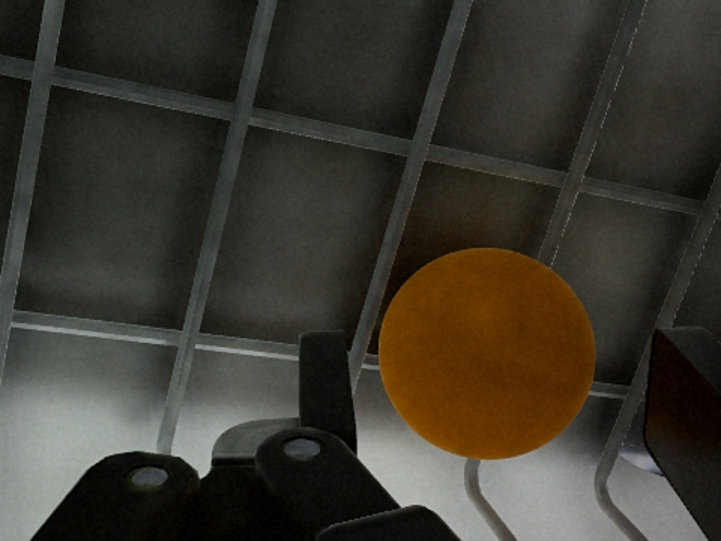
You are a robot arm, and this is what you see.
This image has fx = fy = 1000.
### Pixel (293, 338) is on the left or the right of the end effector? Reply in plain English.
Compared with the jaws, pixel (293, 338) is off to the left.

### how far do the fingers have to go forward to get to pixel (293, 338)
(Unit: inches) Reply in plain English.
Depth-wise, along the approach, pixel (293, 338) lies in front of the fingers by 1.2 in.

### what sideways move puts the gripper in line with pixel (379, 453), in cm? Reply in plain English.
Compared with the fingertips, pixel (379, 453) sits off to the side by 1.4 cm left.

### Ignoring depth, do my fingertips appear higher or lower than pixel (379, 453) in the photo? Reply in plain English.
The fingertips are higher in the photo.

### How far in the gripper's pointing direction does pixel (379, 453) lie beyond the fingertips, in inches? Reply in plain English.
Along where the gripper points, the separation between its tips and pixel (379, 453) is 1.5 in.

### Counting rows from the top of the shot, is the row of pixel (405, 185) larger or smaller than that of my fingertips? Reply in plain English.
The row number is smaller for pixel (405, 185).

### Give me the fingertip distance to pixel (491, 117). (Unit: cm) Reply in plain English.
Measured at the fingertips, my distance to pixel (491, 117) is 5.4 cm.

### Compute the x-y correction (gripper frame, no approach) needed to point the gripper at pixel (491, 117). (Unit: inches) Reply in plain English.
The alignment correction needed for pixel (491, 117) in the gripper's own frame is 0.2 in right and 1.5 in up.

